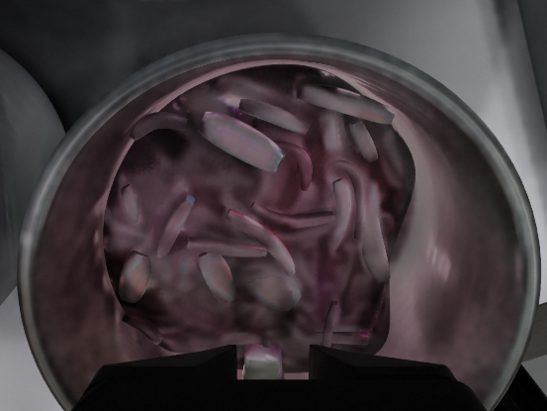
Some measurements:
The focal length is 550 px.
Question: If you measured straight from the point at 276,281 to the point at 235,213 with a ruler, what would you get? Answer in inches.
Answer: 1.1 in

Question: How distant is the point at 249,156 from the point at 245,228? Answer in inches.
Answer: 0.9 in

Question: How much is the distance from the point at 310,119 to the point at 49,332? Answer in inches.
Answer: 3.8 in

Question: Give the depth of the point at 276,281 relative to the camera. Answer in inches.
Answer: 7.1 in

Question: What's the camera depth reading for the point at 245,228? Answer in inches.
Answer: 6.6 in

Question: What is the depth value of the point at 49,332? Answer in inches.
Answer: 6.0 in

Question: Depth-wise, which is further back, the point at 167,276 or the point at 249,156?
Answer: the point at 167,276

Question: Find out if the point at 235,213 is farther than 9 in from the camera
Write 1 for yes and 0 for no.
Answer: 0

